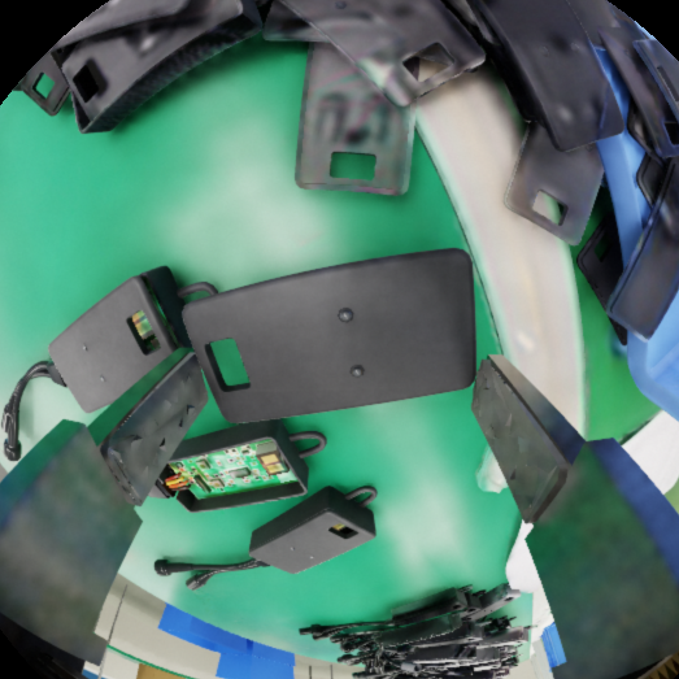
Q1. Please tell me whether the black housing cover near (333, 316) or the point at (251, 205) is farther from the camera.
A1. The point at (251, 205).

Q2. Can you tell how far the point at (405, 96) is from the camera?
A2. 0.069 m.

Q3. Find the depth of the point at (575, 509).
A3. 0.030 m.

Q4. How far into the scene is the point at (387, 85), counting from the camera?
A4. 0.067 m.

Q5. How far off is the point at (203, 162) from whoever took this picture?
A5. 0.084 m.

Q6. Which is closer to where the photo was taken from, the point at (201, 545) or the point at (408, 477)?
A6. The point at (408, 477).

